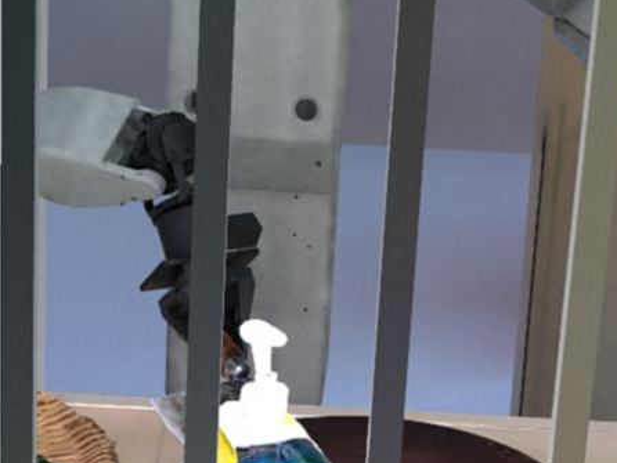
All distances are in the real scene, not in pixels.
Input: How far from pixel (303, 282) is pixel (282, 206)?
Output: Around 0.09 m, point to point.
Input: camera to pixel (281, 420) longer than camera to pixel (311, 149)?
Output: no
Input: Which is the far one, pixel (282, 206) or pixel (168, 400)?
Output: I'd go with pixel (282, 206).
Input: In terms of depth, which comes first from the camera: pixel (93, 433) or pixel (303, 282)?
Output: It looks like pixel (93, 433) is nearer.
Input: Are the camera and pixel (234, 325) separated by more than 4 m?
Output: no
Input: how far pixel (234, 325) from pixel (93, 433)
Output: They're about 0.18 m apart.
